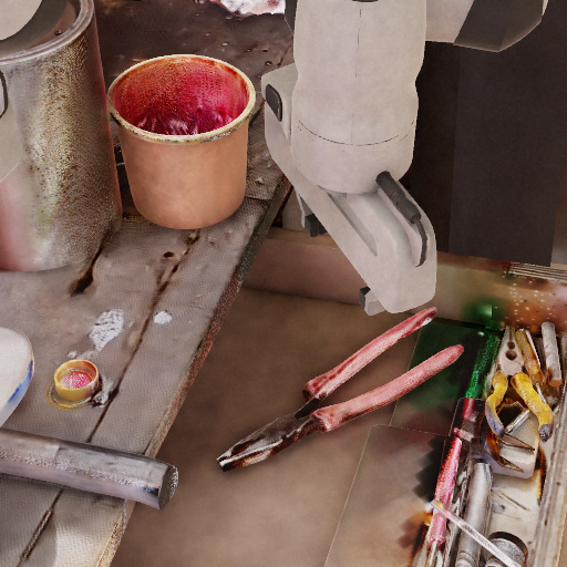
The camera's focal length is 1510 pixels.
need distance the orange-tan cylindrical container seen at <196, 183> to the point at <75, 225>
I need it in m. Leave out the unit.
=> 0.10
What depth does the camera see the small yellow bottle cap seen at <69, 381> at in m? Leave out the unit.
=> 1.13
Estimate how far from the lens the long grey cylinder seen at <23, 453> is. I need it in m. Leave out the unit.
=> 1.05
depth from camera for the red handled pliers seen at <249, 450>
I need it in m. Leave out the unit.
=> 1.20
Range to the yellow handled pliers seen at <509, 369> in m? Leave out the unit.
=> 1.25
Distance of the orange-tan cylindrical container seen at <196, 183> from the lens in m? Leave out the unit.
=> 1.23
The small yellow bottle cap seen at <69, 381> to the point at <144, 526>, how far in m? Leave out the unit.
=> 0.13
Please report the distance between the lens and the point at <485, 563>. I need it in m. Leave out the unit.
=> 1.13
